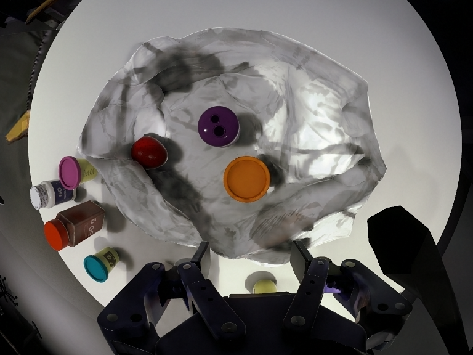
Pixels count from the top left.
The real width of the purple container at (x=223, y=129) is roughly 4 cm.
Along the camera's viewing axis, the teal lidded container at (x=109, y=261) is 27 cm out.
